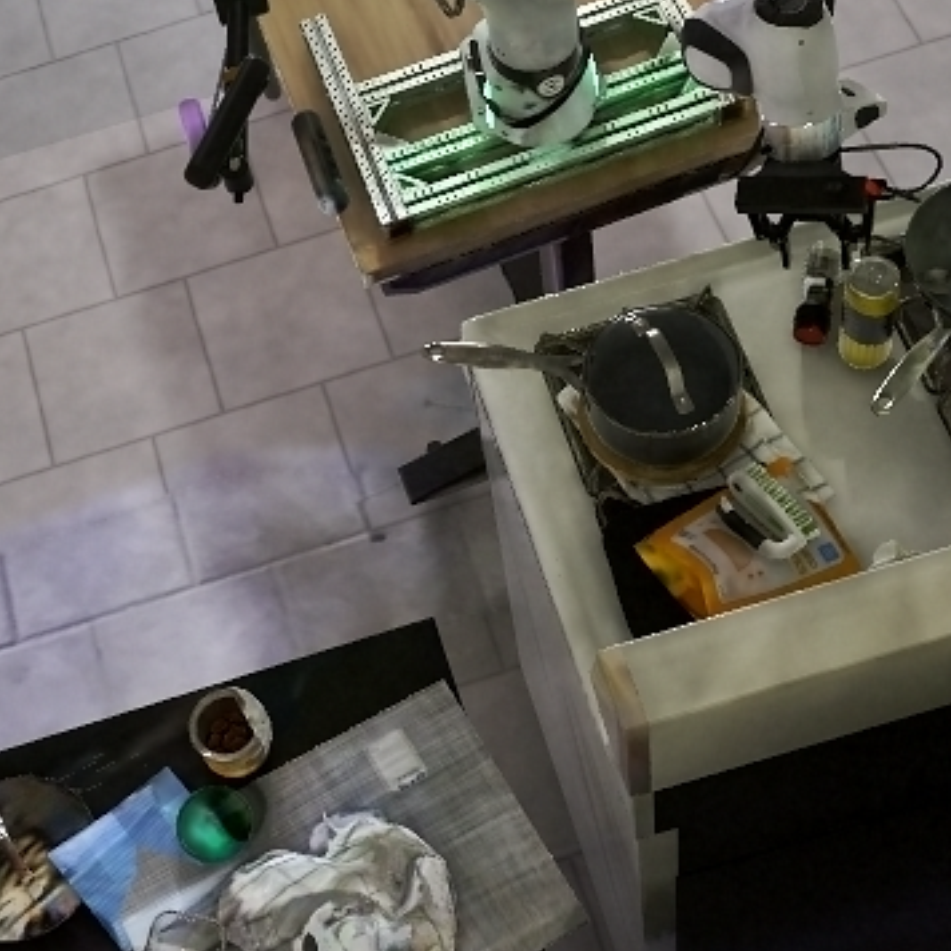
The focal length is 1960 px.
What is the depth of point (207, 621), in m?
3.158
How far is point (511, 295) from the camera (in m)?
3.400
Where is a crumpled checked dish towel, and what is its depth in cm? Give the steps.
Location: (367, 925)
Edges: (219, 905), (454, 905)
Span in the image = 454 - 219 = 235 px
Actual span ≈ 25.2 cm
Distance = focal length * actual span / span in the image = 1960 * 25.2 / 235 = 210.2 cm
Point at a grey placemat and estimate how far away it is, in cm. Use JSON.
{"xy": [377, 773], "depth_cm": 218.0}
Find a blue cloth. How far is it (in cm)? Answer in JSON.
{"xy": [105, 882], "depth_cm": 215.8}
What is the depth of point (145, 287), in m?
3.544
